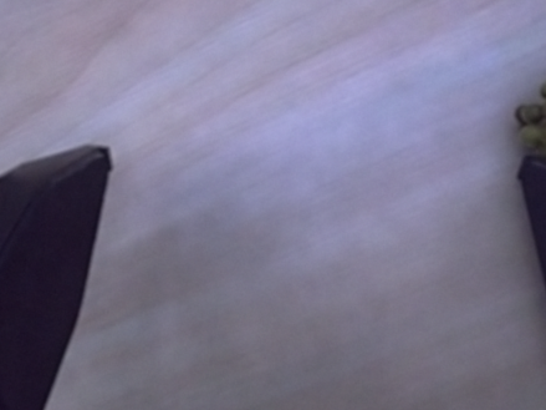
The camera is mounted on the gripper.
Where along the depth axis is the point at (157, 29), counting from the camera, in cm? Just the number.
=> 14.3
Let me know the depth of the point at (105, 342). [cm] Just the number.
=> 12.0
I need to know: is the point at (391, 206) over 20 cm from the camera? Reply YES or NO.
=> NO.
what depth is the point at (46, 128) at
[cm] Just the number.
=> 14.1
